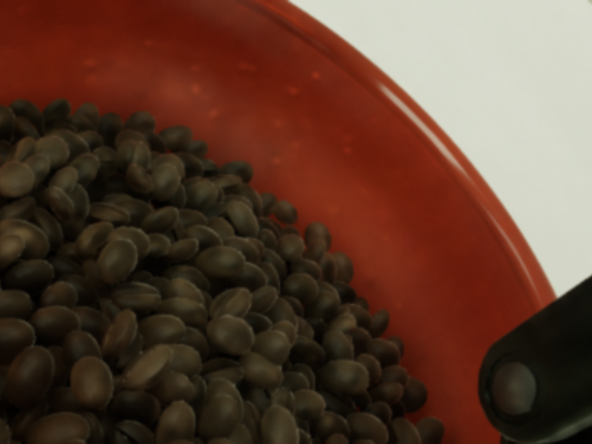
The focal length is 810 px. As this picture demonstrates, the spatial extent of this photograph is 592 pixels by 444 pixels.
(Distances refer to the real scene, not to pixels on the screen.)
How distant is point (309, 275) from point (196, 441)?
2.61 inches

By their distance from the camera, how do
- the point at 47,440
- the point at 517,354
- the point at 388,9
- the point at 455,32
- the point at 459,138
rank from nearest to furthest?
the point at 517,354, the point at 47,440, the point at 459,138, the point at 388,9, the point at 455,32

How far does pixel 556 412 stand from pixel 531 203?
31.7cm

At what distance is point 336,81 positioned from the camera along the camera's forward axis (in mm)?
211

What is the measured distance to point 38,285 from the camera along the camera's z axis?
14.8 centimetres

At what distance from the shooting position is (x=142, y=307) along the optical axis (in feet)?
0.503

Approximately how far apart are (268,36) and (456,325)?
8.7cm

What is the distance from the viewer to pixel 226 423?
0.470 ft

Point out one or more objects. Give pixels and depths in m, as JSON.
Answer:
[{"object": "coffee bean", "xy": [268, 378], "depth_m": 0.160}]

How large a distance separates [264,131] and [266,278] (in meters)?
0.047

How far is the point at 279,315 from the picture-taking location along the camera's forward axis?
17.8 centimetres

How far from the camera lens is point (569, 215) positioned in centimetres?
40.4

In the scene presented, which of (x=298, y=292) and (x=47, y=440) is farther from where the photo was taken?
(x=298, y=292)

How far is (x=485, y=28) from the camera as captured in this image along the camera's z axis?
0.504m

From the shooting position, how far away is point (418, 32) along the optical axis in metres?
0.434

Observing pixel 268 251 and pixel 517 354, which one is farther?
pixel 268 251

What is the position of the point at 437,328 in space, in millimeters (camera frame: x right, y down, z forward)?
(36, 27, 206)

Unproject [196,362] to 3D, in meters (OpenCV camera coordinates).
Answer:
(-0.019, 0.026, 0.151)
